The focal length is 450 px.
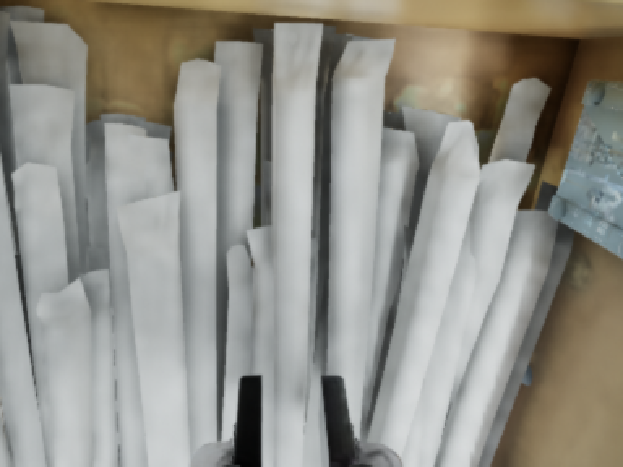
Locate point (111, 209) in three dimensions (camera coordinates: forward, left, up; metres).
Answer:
(0.147, 0.068, 0.008)

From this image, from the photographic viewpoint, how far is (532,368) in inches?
6.90

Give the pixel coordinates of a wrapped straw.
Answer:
(292, 235)

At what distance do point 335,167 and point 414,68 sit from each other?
54 mm

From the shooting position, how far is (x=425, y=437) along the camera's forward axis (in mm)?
188

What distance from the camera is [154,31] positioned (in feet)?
0.49

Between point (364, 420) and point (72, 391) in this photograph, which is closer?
point (72, 391)

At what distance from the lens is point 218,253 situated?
0.541ft

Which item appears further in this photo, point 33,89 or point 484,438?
point 484,438

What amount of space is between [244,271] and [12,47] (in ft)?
0.34

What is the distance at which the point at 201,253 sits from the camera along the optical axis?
0.16 meters

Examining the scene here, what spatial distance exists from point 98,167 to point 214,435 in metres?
0.12

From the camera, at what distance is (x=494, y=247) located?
15.5 cm

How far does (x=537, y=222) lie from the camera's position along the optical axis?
0.503 feet

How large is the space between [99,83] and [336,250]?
103 millimetres

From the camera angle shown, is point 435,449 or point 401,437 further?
point 435,449

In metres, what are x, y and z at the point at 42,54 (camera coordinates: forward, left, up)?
(0.135, 0.084, 0.056)

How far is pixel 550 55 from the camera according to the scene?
6.41 inches
